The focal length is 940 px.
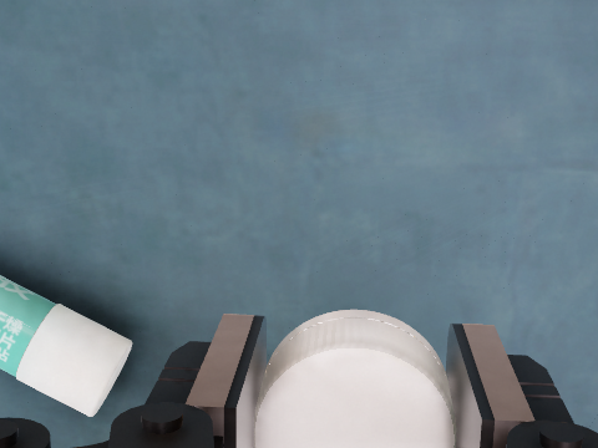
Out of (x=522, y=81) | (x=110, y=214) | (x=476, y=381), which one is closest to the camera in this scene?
(x=476, y=381)

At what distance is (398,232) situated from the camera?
27.1 centimetres

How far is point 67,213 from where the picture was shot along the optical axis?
0.280 m

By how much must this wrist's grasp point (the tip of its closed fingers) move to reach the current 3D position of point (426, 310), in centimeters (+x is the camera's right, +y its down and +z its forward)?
(2.8, -0.1, 12.6)

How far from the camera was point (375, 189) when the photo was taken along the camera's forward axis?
26.8cm

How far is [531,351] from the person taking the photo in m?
0.276

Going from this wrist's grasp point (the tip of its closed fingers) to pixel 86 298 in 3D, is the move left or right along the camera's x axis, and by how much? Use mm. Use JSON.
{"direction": "left", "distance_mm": 74}

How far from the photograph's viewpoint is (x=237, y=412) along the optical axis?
4.72 inches

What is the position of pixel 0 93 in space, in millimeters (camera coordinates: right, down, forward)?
(-87, -38, 272)

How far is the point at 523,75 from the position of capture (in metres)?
0.255

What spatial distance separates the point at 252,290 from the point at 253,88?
2.36 inches

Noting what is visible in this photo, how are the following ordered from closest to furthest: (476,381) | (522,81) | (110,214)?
(476,381), (522,81), (110,214)

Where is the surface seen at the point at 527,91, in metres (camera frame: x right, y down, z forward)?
(0.062, -0.036, 0.256)

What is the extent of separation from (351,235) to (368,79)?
1.79 inches

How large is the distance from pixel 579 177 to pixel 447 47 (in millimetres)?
51

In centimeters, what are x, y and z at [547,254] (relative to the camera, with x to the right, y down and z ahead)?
(7.0, 0.9, 26.8)

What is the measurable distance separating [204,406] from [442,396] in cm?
3.8

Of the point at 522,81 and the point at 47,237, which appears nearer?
the point at 522,81

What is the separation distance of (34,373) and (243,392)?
158mm

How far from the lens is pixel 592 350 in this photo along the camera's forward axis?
10.79 inches

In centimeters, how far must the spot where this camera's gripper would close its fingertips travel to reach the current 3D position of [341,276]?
12.6

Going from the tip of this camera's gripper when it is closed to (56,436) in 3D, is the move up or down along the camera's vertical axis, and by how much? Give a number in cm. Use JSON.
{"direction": "down", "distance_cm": 4.1}

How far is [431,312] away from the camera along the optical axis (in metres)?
0.276

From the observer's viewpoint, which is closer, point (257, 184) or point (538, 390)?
point (538, 390)

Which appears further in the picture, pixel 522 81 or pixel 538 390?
pixel 522 81

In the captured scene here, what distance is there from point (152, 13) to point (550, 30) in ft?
0.355

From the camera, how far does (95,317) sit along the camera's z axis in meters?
0.288
